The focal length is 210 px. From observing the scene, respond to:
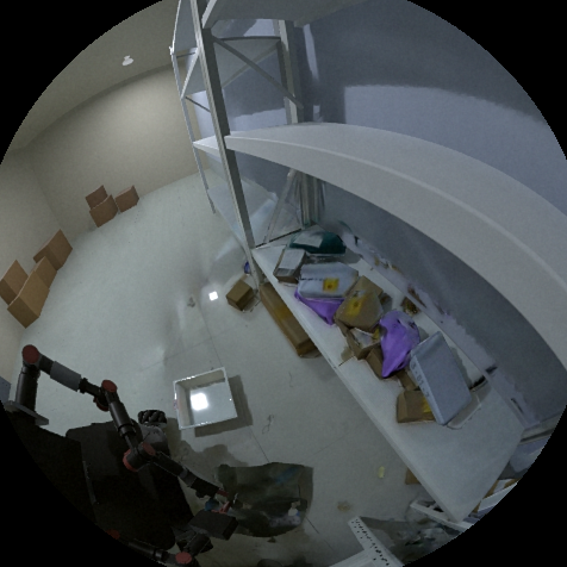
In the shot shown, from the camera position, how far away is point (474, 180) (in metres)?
0.167

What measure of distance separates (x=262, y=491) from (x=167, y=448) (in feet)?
1.417

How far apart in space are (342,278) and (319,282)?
87mm

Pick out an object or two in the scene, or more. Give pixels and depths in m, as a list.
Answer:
- white plastic tray [209,399]: 0.890 m
- grey parcel [430,369]: 0.426 m
- purple bag parcel [394,323]: 0.562 m

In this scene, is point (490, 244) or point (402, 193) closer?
point (490, 244)

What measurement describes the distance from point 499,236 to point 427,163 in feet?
0.512

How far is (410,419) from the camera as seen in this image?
1.344 ft

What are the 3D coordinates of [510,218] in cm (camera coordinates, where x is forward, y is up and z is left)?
(10.5, 5.8, -20.4)

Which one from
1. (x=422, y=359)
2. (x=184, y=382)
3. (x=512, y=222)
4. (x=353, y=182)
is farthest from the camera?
(x=184, y=382)

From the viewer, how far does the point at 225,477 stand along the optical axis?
530 mm

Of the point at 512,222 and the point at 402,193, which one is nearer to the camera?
the point at 512,222

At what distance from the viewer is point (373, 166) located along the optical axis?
19.4 centimetres

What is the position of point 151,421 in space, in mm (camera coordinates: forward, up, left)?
(684, -620, 593)

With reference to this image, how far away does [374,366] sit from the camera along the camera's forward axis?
55.5 cm

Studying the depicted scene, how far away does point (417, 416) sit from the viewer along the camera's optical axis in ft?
1.290

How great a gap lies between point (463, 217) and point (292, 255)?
0.747 metres

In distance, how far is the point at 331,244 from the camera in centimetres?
84.8

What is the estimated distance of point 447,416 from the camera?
332 millimetres
